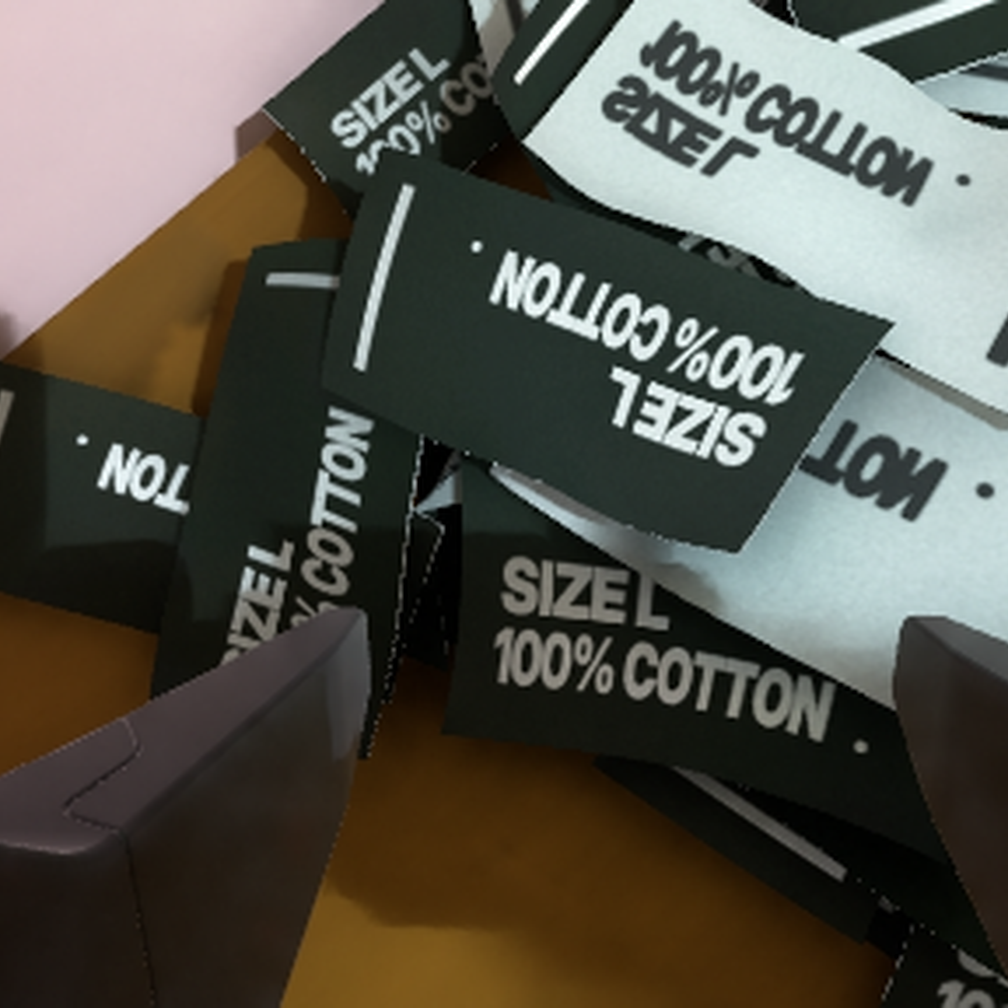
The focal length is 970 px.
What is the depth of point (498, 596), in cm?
16.2
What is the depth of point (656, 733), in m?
0.154
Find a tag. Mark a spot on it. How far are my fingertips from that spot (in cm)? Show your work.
Where the fingertips would meet: at (627, 657), depth ≈ 10.9 cm
Tag: at (92, 495), depth ≈ 18.8 cm
Ahead = object depth - fingertip depth = 18.8 - 10.9 = 7.9 cm
Right of the fingertips ≈ -9.3 cm
Down from the fingertips ≈ -1.9 cm
Distance = √(ahead² + right² + down²) = √(7.9² + (-9.3)² + (-1.9)²) = 12.3 cm
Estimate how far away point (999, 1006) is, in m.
0.147
